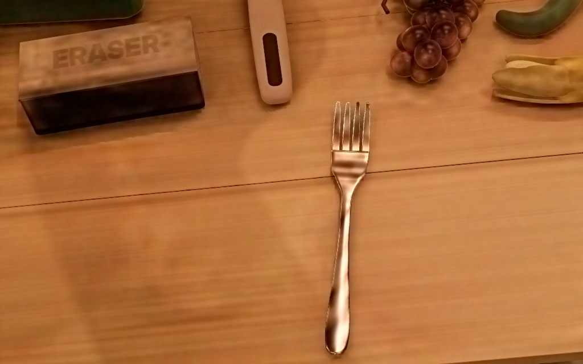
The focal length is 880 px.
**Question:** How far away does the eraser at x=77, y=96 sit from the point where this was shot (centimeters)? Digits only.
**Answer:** 62.8

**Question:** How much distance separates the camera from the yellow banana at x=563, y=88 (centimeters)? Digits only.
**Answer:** 62.0

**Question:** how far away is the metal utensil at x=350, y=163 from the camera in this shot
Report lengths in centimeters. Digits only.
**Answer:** 62.1

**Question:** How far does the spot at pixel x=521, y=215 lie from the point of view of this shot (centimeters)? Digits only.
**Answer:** 59.2

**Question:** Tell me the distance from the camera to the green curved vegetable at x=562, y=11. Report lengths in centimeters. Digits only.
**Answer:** 66.9

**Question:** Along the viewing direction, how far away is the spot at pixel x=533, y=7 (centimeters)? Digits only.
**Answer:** 69.7

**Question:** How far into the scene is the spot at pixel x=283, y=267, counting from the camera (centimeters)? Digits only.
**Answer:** 58.1

